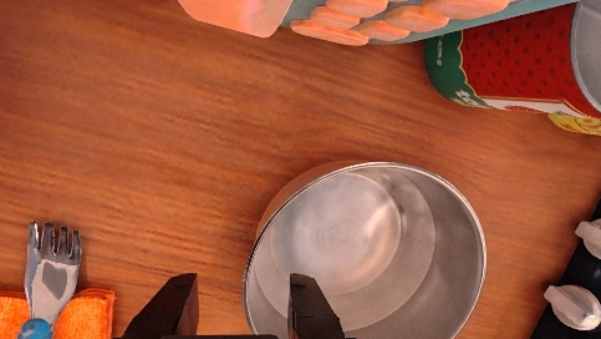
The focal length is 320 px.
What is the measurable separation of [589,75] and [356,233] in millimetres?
129

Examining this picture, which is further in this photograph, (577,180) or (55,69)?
(577,180)

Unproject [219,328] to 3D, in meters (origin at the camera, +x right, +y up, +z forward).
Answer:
(-0.052, -0.099, 0.203)

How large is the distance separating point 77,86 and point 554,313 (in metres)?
0.328

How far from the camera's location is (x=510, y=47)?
129mm

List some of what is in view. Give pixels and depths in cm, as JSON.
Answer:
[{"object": "blue handled fork", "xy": [50, 296], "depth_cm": 16.5}]

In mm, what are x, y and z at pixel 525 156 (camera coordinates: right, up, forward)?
(139, 9, 216)

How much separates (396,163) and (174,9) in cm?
12.8

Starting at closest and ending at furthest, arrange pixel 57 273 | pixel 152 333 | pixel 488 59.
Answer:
1. pixel 152 333
2. pixel 488 59
3. pixel 57 273

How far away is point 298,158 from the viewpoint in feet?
0.605

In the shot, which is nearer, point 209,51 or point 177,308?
point 177,308

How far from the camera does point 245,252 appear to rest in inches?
7.59

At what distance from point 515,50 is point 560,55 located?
17mm

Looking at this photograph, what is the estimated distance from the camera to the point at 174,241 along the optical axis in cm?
18.2

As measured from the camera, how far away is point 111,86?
0.153 m

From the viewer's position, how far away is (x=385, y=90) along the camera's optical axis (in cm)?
18.5

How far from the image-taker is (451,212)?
17.0 centimetres

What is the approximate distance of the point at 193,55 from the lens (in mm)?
158
